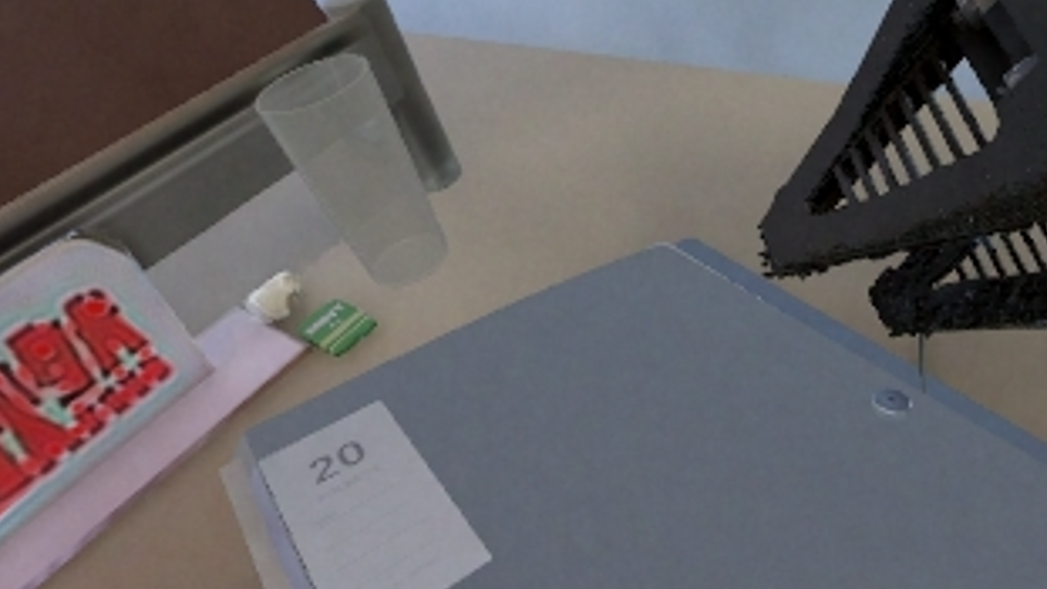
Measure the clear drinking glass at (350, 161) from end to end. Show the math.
True size ≈ 13.6 cm
Opposite edges: (303, 67), (410, 282)
Size in pixels = √((410 − 303)² + (282 − 67)²) = 240 px
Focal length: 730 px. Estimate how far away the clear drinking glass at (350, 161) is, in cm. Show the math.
Distance = focal length × true size / size in pixels = 730 × 13.6 / 240 = 41.4 cm
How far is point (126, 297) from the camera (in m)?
0.374
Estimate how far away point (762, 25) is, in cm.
177.9
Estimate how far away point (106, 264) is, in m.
0.361
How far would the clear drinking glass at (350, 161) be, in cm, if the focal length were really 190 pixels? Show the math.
Distance = focal length × true size / size in pixels = 190 × 13.6 / 240 = 10.8 cm
